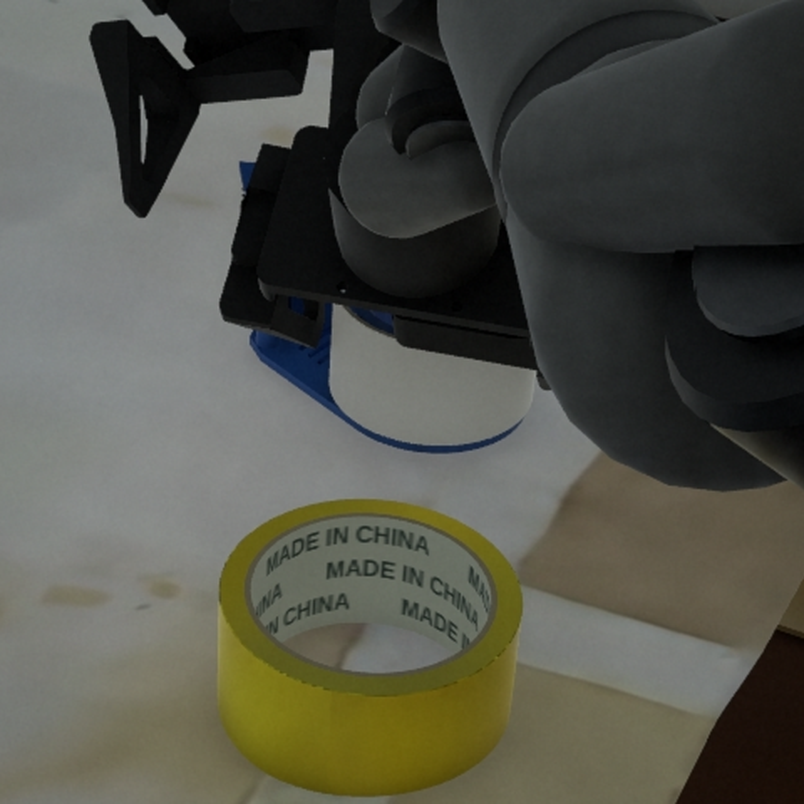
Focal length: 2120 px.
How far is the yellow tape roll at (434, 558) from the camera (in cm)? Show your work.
Actual size ≈ 9.3 cm
Edge pixels: (218, 648), (517, 648)
Size in pixels = 517 - 218 = 299 px
Depth = focal length × actual size / size in pixels = 2120 × 9.3 / 299 = 65.9 cm
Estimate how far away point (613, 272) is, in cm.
36.1
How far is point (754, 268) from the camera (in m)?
0.310
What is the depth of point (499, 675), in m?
0.653
